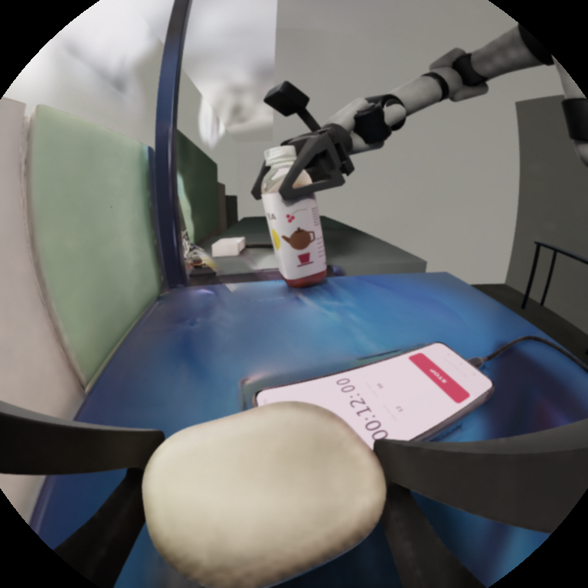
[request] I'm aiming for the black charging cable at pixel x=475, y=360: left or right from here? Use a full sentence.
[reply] In this image, the black charging cable at pixel x=475, y=360 sits on the gripper's right.
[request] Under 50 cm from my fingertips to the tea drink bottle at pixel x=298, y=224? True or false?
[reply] True.
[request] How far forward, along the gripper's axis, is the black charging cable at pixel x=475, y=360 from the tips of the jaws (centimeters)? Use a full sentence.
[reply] Along the gripper's pointing direction, the black charging cable at pixel x=475, y=360 lies ahead of the fingertips by 9.6 cm.
